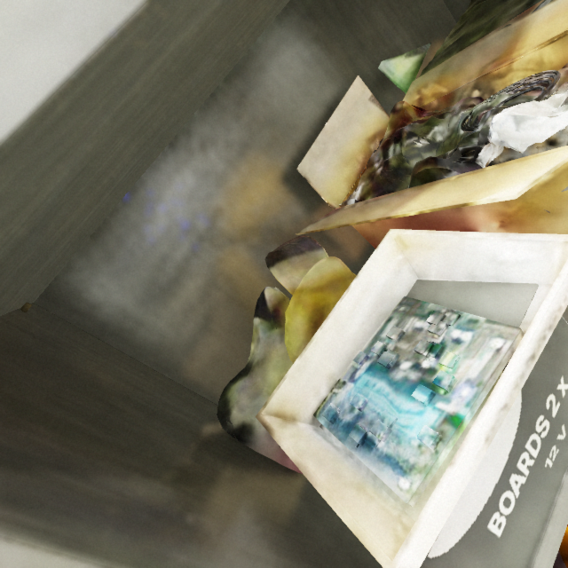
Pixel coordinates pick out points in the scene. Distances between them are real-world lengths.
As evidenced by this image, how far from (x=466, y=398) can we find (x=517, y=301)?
0.249ft

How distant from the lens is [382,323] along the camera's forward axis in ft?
0.951

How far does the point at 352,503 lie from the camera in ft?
0.646

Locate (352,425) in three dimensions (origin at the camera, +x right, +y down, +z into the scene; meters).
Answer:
(0.050, 0.103, 0.249)

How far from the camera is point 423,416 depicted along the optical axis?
215 millimetres

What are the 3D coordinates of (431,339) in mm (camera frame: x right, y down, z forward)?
(105, 39, 244)

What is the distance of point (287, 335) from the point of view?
14.02 inches

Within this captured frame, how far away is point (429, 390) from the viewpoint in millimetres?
217

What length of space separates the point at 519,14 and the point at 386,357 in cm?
49.8

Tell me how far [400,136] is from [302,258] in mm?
257

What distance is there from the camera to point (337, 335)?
11.53 inches

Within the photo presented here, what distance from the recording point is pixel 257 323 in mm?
410

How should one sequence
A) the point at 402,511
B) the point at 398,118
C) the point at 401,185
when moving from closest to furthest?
1. the point at 402,511
2. the point at 401,185
3. the point at 398,118

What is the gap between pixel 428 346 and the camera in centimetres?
23.6

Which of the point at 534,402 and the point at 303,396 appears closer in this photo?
the point at 534,402

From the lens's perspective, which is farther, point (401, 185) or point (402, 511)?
point (401, 185)

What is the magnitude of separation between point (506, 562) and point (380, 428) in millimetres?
117

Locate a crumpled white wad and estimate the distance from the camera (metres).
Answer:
[512, 123], 0.286 metres
